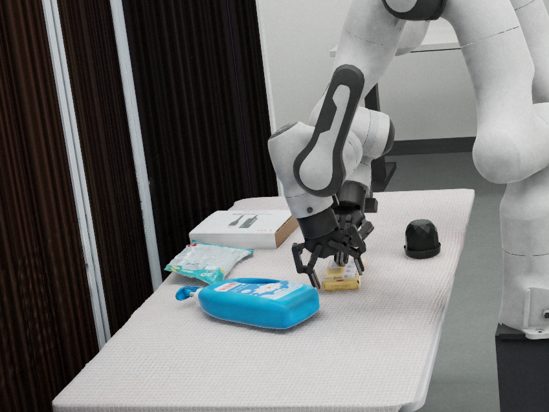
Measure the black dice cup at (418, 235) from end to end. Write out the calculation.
Actual size ~ 7.0 cm
Opposite edges: (405, 236), (437, 234)
Size in pixels = sqrt((437 - 405)**2 + (236 - 234)**2) = 32 px
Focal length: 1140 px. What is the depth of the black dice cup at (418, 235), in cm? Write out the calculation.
Distance = focal length * actual size / size in pixels = 1140 * 7.0 / 32 = 249.4 cm
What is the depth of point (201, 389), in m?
1.950
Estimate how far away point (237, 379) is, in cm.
197.1
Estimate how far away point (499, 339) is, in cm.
204.6
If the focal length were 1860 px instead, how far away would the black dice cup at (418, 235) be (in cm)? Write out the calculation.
Distance = focal length * actual size / size in pixels = 1860 * 7.0 / 32 = 406.9 cm
